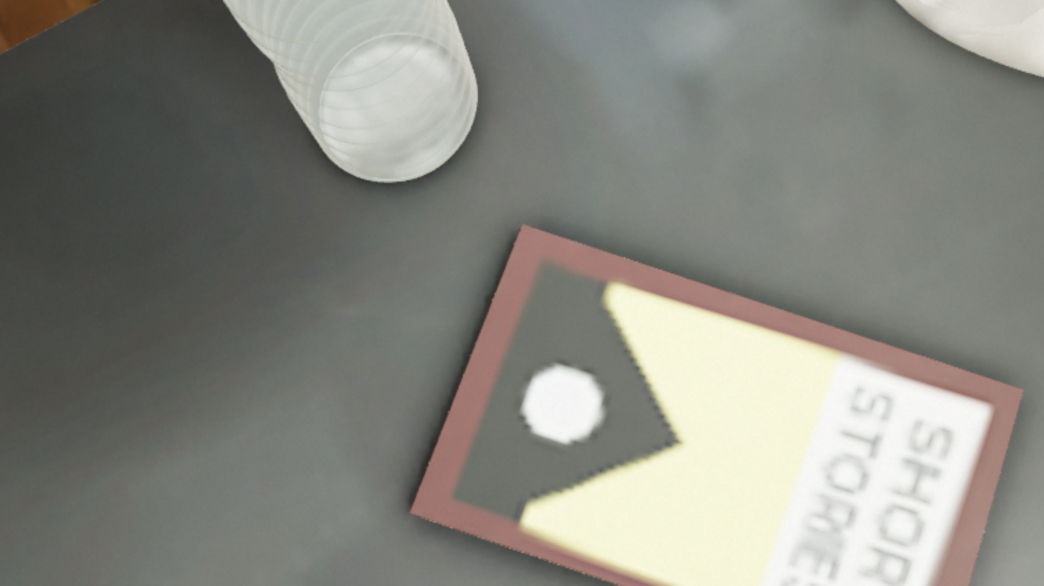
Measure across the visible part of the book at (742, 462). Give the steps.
Real span ~ 17.6 cm
Opposite edges: (465, 370), (980, 542)
Span in the image = sqrt((980 - 465)**2 + (542 - 370)**2) = 543 px
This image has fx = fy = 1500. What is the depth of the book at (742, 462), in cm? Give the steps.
Distance from the camera = focal length * real span / span in the image = 1500 * 17.6 / 543 = 48.6 cm
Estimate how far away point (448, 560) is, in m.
0.524
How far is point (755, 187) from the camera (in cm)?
53.0
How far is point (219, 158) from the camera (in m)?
0.573
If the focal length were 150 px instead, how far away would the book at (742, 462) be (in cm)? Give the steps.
Distance from the camera = focal length * real span / span in the image = 150 * 17.6 / 543 = 4.9 cm
